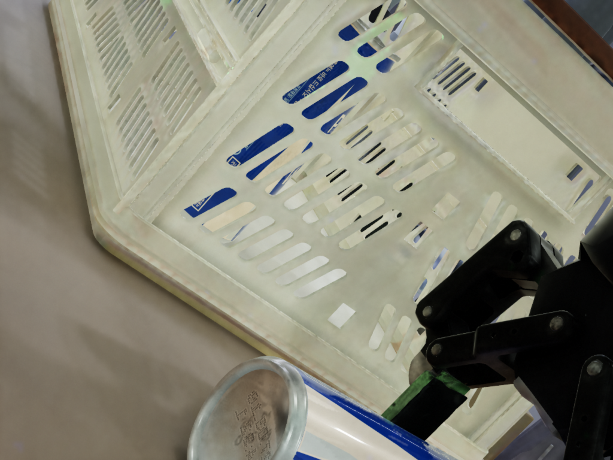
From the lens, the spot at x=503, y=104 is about 30.7 in away.
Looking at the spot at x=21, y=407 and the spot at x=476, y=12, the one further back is the spot at x=476, y=12.
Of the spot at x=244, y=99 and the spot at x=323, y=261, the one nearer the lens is the spot at x=244, y=99.
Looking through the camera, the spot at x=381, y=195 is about 21.2 in away.
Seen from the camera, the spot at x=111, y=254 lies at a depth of 20.3 in.
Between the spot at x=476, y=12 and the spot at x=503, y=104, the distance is 11.2 in.
